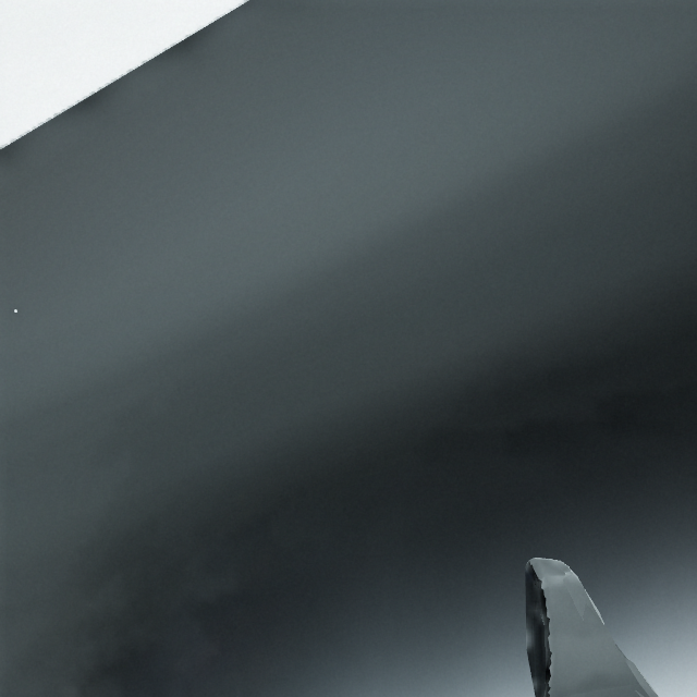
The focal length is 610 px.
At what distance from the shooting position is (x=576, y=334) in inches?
7.64

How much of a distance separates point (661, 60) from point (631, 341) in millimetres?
87

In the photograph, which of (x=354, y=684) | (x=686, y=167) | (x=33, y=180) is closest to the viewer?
(x=686, y=167)

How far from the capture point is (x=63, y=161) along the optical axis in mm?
228

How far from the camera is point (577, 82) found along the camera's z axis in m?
0.193

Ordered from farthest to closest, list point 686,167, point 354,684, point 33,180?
1. point 33,180
2. point 354,684
3. point 686,167

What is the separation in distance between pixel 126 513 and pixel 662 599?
0.185 meters

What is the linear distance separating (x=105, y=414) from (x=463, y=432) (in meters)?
0.131

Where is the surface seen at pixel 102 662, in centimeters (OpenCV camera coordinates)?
(-9.2, 11.8, 22.8)

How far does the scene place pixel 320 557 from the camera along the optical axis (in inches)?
8.32

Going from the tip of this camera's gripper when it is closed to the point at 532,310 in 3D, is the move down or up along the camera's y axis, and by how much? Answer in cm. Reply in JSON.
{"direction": "up", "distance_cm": 5.8}

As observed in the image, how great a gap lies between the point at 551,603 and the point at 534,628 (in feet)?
0.043

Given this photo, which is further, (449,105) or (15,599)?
(15,599)

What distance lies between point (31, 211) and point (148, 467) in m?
0.107

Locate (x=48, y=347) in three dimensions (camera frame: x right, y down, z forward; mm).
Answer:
(-114, 0, 230)

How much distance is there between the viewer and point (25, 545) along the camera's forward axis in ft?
0.767

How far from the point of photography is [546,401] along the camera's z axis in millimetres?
196

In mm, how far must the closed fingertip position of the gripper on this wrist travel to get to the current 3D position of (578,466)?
86

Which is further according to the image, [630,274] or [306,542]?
[306,542]

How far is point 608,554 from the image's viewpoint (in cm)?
19.3

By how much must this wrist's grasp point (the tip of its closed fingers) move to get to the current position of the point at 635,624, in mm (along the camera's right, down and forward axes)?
(36, 42, 81)

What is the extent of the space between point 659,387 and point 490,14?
0.131 metres

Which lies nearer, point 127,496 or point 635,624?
point 635,624

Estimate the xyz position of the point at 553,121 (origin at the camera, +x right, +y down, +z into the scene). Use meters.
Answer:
(0.066, -0.072, 0.194)

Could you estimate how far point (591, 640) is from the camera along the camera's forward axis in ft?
0.261

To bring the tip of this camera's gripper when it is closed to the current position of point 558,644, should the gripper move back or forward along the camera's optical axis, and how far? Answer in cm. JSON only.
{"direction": "back", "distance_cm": 3.1}

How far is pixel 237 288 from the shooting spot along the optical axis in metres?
0.215
